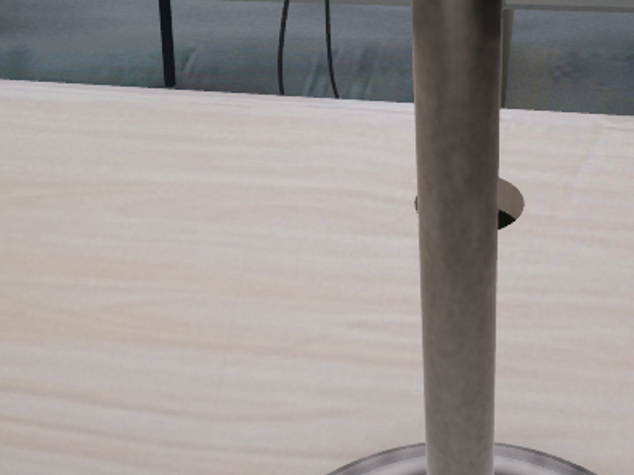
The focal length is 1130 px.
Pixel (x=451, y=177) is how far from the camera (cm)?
22.7
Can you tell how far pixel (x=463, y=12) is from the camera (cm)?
20.5
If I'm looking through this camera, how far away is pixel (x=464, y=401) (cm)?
26.4
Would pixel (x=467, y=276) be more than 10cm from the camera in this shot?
Yes.
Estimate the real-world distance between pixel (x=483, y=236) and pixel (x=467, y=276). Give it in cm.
1.0
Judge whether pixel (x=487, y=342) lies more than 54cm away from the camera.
No.
